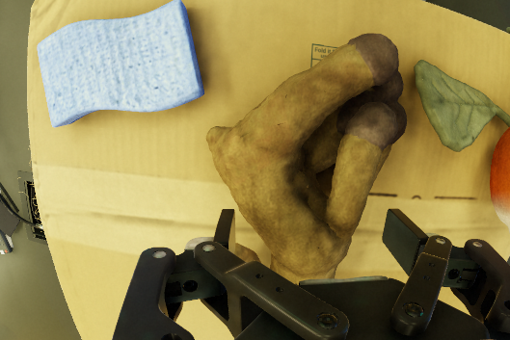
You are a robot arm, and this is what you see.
How big is the gap between the gripper tips and pixel [496, 245] in cm?
21.9 centimeters

How big is the gap between the gripper tips and pixel [144, 78] in cm?
12.7 centimeters

How big is the gap between the gripper tips and pixel [362, 231] in cm?
7.0 centimeters

